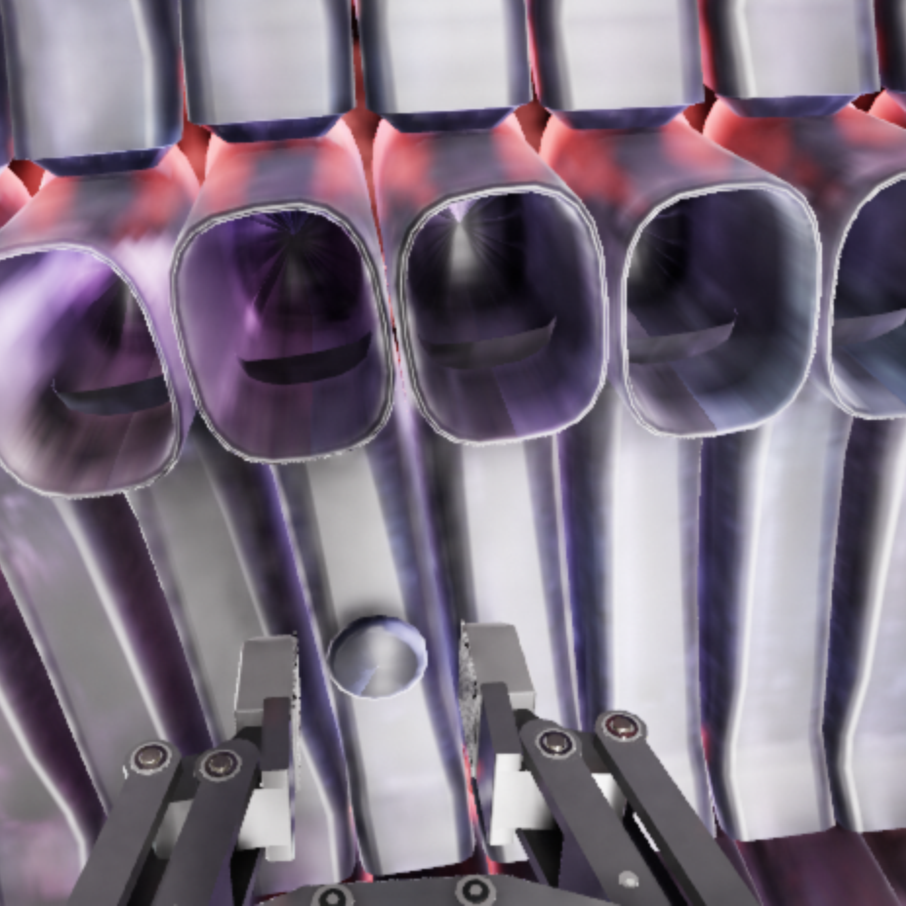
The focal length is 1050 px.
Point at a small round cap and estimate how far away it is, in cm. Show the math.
Pixel: (371, 655)
Opposite edges: (328, 664), (425, 650)
Size in the image = sqrt((425 - 328)^2 + (664 - 650)^2) = 98 px
True size: about 1.7 cm
Depth = focal length * true size / size in the image = 1050 * 1.7 / 98 = 18.2 cm
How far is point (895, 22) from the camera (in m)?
0.145
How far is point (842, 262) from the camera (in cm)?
16.7
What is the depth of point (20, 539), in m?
0.170
